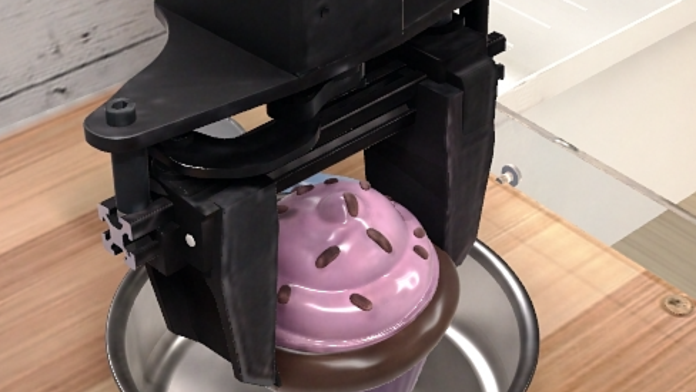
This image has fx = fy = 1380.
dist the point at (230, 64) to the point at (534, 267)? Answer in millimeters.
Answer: 148
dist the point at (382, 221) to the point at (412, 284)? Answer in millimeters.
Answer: 14
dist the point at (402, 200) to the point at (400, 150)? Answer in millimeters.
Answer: 13
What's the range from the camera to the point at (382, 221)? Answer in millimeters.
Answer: 281
